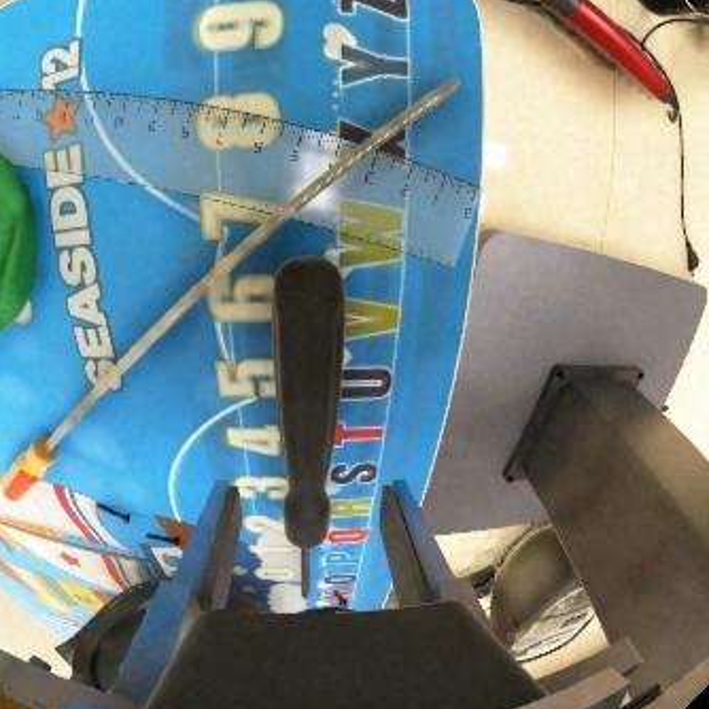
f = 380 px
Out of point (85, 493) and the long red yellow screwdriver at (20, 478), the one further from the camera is point (85, 493).
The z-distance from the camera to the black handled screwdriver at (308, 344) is 93 millimetres.
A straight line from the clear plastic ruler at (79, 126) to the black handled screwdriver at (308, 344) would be 91 millimetres long.
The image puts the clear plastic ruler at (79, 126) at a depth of 70 millimetres.
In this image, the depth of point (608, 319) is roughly 414 millimetres.
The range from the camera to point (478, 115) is 87 millimetres.
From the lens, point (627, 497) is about 299 millimetres away.
